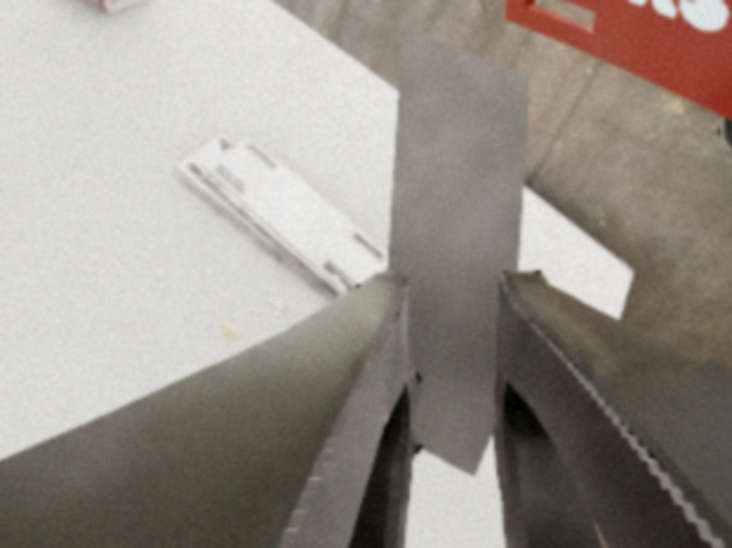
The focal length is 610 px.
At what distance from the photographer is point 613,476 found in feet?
0.09

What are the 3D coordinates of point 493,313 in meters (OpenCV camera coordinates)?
(0.015, 0.005, 0.073)

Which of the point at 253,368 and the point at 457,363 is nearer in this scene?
the point at 253,368

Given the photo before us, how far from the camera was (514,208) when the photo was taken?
70 millimetres

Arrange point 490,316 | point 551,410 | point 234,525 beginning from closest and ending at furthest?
point 234,525 → point 551,410 → point 490,316

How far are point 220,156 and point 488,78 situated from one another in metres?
0.17

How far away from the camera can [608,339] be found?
1.57 inches

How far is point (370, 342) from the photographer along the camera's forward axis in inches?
1.65

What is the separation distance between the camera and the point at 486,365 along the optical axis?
75 mm

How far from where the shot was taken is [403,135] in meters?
0.07

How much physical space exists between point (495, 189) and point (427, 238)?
0.40 inches

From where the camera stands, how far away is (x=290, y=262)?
21.8cm

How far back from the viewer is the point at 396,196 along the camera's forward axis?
0.07 m

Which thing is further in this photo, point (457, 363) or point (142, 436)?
point (457, 363)

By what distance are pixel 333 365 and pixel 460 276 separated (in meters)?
0.04

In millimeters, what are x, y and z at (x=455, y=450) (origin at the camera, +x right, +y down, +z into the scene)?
(11, 23, 78)

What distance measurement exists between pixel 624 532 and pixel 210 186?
0.21 metres

